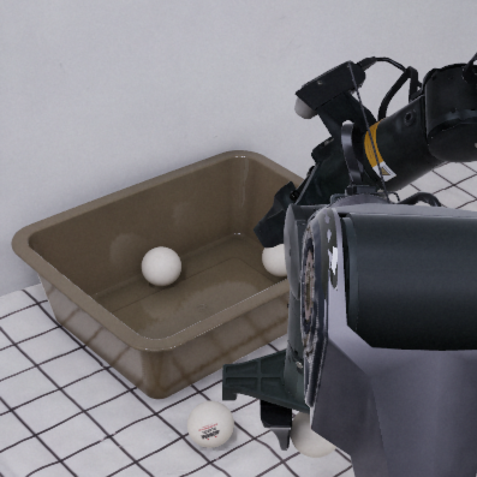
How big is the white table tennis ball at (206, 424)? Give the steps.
Physical span ≈ 4.0 cm
Opposite edges: (187, 424), (234, 424)
Apparent span = 234 - 187 = 47 px
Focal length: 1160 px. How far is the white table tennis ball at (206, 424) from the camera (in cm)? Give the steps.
Distance = focal length × physical span / apparent span = 1160 × 4.0 / 47 = 98.7 cm
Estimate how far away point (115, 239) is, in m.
1.168
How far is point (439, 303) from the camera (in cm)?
44.8
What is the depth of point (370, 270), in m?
0.444
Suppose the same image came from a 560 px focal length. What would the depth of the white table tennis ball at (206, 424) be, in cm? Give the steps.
Distance = focal length × physical span / apparent span = 560 × 4.0 / 47 = 47.7 cm
